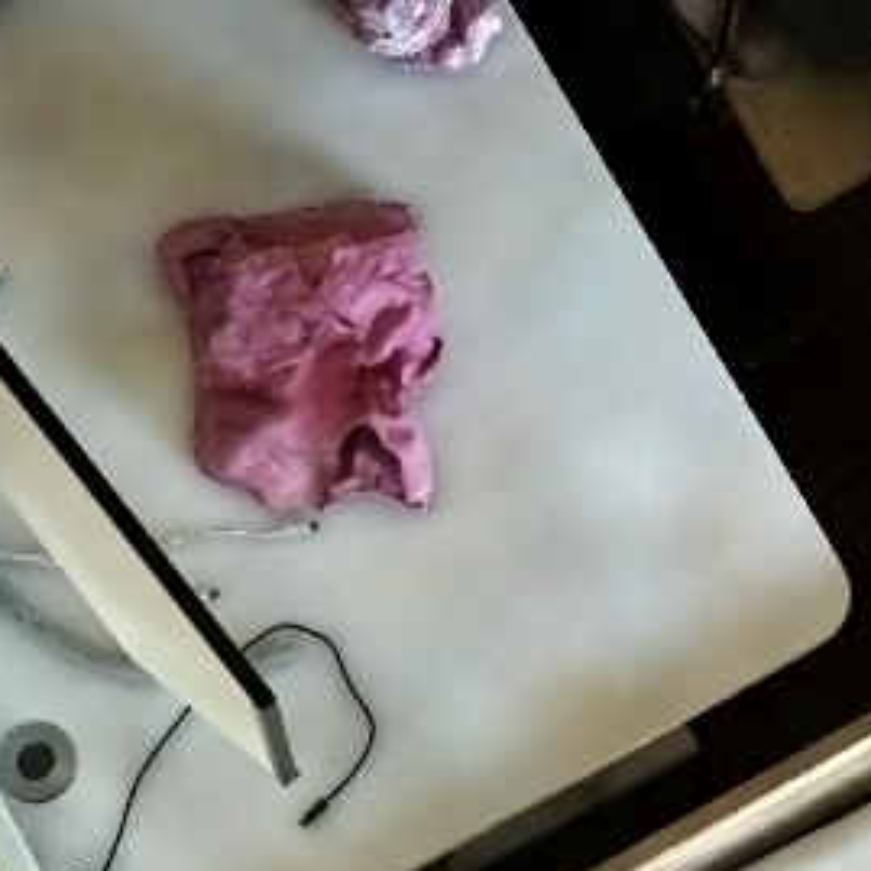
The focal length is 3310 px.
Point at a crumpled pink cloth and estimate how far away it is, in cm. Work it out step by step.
Position in the image: (299, 296)
Edges: (291, 211), (322, 511)
Size in pixels = √((322 − 291)² + (511 − 211)²) = 302 px
Real size ≈ 25.1 cm
Distance from the camera = focal length × real size / size in pixels = 3310 × 25.1 / 302 = 275.1 cm
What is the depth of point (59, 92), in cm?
278.4
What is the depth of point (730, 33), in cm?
301.7
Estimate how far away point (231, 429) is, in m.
2.667
